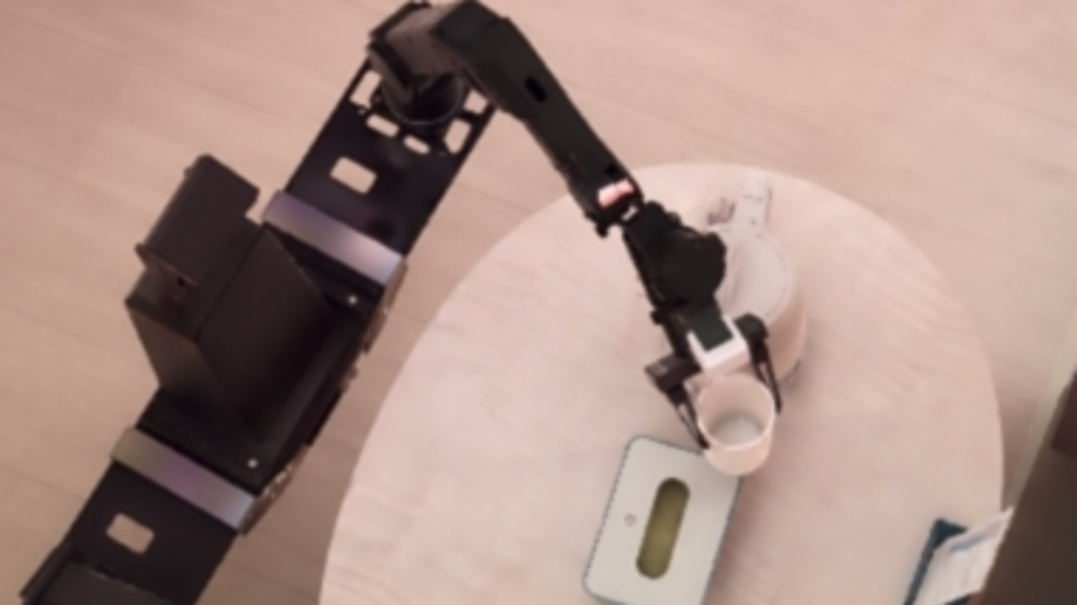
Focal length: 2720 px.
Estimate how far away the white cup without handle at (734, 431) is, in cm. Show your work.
True span ≈ 10.0 cm
Edges: (734, 373), (734, 474)
Span in pixels = 474 - 373 = 101 px
Depth = focal length · true span / span in pixels = 2720 · 10.0 / 101 = 269.3 cm
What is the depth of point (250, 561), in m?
3.474
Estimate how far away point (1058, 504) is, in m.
3.397
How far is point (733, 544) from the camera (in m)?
2.679
